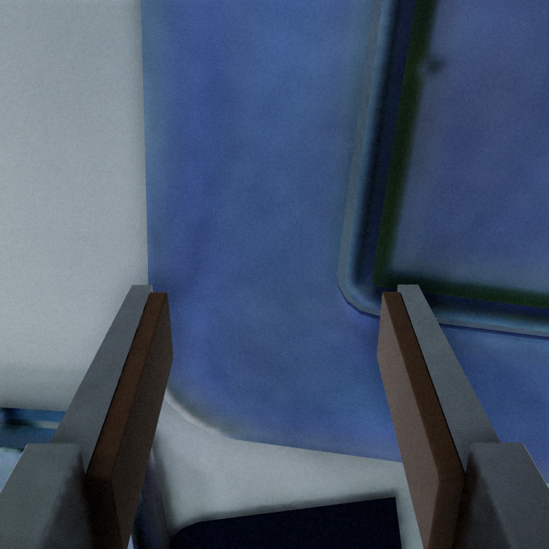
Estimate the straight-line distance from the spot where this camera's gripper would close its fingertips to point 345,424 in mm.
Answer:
35

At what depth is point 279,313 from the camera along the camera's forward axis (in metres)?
0.129

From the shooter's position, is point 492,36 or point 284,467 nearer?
point 492,36

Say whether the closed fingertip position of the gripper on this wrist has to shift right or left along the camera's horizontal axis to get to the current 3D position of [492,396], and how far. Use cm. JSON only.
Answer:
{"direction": "right", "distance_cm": 4.5}

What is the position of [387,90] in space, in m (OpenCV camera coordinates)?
(0.019, -0.031, 0.106)

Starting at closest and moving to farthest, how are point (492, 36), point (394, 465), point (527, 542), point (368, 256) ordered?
point (527, 542) → point (492, 36) → point (368, 256) → point (394, 465)

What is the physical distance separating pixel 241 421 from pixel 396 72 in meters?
0.082

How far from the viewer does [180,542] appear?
6.53 inches

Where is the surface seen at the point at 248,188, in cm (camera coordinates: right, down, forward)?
(-0.5, -1.6, 11.8)

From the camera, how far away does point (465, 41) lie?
10.2cm

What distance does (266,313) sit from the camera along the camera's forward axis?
0.130 m

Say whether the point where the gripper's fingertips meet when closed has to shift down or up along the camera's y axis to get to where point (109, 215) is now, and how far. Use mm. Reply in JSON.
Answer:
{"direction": "up", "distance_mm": 21}

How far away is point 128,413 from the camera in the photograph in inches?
3.43

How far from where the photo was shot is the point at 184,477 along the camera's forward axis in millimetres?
158

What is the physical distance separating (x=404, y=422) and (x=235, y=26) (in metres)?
0.069

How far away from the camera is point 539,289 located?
0.120 metres

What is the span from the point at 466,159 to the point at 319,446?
72mm

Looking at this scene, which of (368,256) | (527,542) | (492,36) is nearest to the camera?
(527,542)

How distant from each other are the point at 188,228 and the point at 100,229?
0.062 ft

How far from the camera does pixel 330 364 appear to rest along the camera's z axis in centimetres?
13.4

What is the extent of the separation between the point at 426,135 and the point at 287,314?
0.145 ft

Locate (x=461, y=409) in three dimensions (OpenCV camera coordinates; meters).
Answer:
(0.025, 0.018, 0.087)

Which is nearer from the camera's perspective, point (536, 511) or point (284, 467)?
point (536, 511)

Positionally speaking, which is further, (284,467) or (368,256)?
(284,467)

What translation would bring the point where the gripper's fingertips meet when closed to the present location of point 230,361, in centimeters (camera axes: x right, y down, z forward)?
(-1.0, 0.9, 1.5)

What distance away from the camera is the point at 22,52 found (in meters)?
0.113
